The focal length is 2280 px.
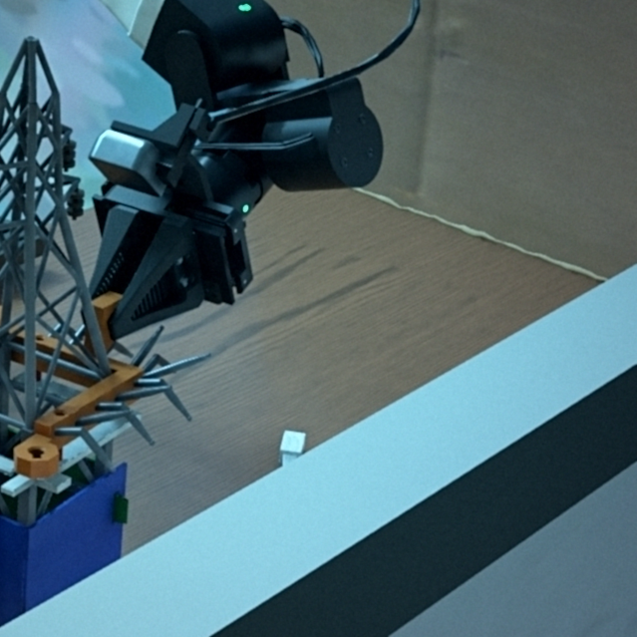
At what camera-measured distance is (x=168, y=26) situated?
4.957 ft

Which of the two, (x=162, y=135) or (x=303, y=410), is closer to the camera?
(x=162, y=135)

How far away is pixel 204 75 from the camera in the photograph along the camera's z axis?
58.84 inches

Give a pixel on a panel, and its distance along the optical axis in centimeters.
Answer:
(120,500), 146.3 centimeters

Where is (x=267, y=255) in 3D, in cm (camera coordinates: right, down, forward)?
(-4.7, -5.8, 211.9)

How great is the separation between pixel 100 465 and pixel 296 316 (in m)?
0.577

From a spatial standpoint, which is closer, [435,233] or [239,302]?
[239,302]

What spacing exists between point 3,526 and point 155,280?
0.604ft

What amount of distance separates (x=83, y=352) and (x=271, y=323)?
575 millimetres

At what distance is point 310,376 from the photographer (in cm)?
190.4

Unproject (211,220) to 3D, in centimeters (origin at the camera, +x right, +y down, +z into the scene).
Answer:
(-6.8, -6.3, 146.0)

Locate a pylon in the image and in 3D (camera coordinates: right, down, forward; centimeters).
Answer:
[28, 107], at (-16.8, -12.2, 131.7)

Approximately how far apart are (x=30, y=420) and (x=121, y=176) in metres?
0.174

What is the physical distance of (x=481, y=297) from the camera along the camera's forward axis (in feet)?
6.826

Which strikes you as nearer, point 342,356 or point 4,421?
point 4,421

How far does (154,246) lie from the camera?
1448 millimetres

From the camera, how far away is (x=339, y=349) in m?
1.956

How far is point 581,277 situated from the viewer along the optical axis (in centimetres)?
214.3

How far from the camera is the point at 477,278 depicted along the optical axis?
83.37 inches
